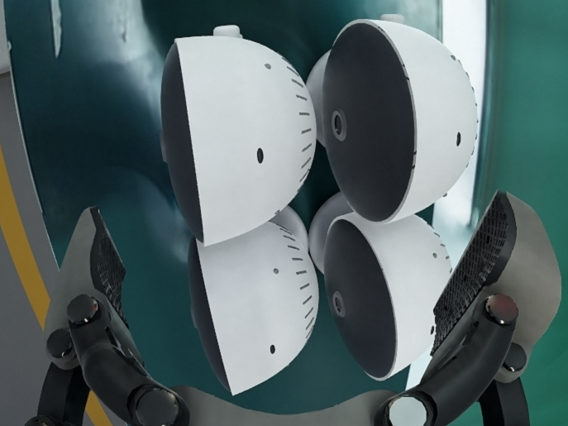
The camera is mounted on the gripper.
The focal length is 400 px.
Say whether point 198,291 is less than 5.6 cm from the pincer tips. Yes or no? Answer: no
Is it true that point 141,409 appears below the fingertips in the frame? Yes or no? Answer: yes
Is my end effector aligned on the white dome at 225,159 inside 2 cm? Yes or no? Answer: no
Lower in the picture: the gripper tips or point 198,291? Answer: point 198,291
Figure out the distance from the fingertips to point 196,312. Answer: approximately 12.0 cm
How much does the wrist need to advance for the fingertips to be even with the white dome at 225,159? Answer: approximately 3.2 cm
